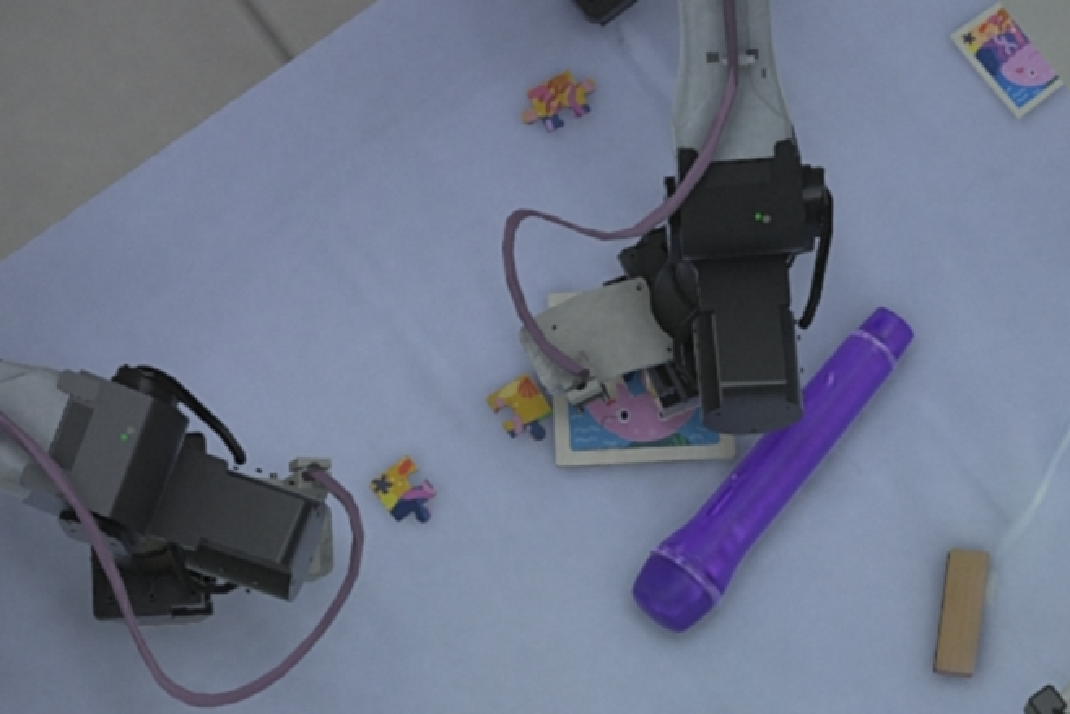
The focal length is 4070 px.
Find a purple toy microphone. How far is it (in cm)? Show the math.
Position in the image: (774, 474)
Edges: (649, 616), (912, 328)
Span in pixels = sqrt((912 - 649)**2 + (616 - 328)**2) = 390 px
Real span ~ 24.1 cm
Distance from the camera = focal length * real span / span in pixels = 4070 * 24.1 / 390 = 251.5 cm
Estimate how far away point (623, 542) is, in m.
2.460
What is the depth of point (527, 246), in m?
2.502
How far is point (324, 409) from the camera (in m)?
2.479
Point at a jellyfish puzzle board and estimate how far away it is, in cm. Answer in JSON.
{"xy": [683, 451], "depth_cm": 246.7}
